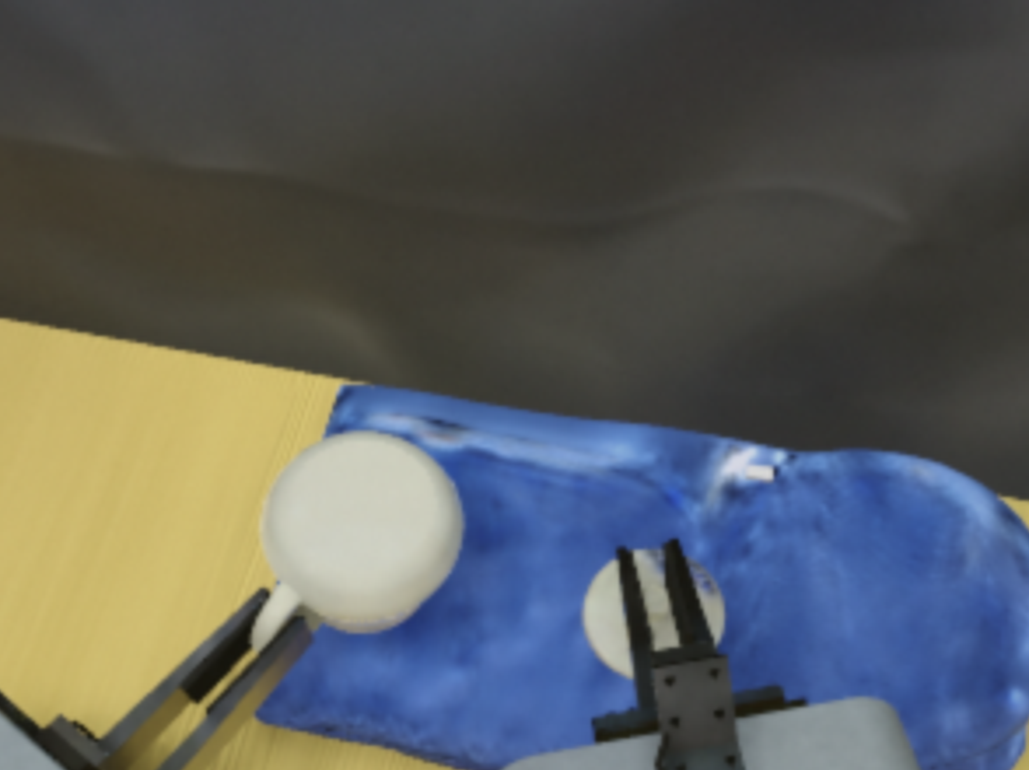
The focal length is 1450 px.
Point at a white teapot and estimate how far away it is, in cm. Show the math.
Location: (334, 544)
Endpoints: (262, 549), (461, 514)
Apparent size = sqrt((461 - 262)^2 + (549 - 514)^2) = 202 px
Physical size ≈ 8.3 cm
Depth = focal length * physical size / apparent size = 1450 * 8.3 / 202 = 59.6 cm
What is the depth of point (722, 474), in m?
0.724
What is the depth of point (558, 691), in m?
0.684
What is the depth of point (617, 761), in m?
0.521
